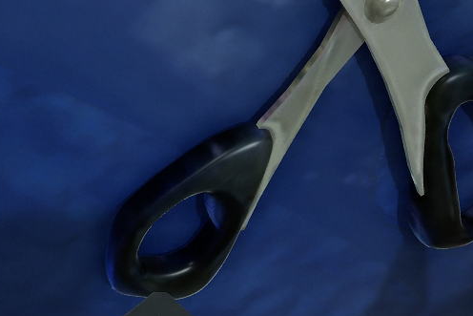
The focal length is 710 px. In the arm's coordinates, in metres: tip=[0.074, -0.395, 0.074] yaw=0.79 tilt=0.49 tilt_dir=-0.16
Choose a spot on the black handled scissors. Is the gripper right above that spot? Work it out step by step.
Black handled scissors: at (434, 95)
Where the gripper would land: (117, 200)
Error right in the picture ~ 0.095 m
Error up in the picture ~ 0.024 m
Picture right, in the arm's axes = (cos(yaw), sin(yaw)) = (cos(0.79), sin(0.79)) = (0.704, 0.710)
Picture up, in the arm's axes = (-sin(yaw), cos(yaw)) = (-0.710, 0.704)
Move = error right * picture right + error up * picture up = 0.095 * (0.704, 0.710) + 0.024 * (-0.710, 0.704) = (0.050, 0.084) m
New position = tip + move = (0.074, -0.395) + (0.050, 0.084) = (0.124, -0.311) m
Length of the move = sqrt(0.050**2 + 0.084**2) = 0.098 m
Lined up (within 0.02 m)? 0.098 >= 0.02, so no
